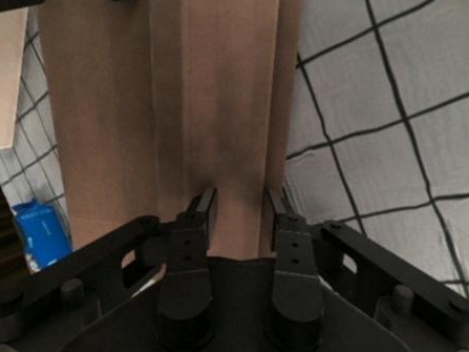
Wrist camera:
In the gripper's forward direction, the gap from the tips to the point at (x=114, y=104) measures 7 cm.
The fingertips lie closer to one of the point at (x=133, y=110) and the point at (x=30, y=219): the point at (x=133, y=110).
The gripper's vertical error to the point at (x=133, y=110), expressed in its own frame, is 6 cm up.
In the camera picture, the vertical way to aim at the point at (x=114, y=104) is up.
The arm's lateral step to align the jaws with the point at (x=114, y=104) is 10 cm to the left.
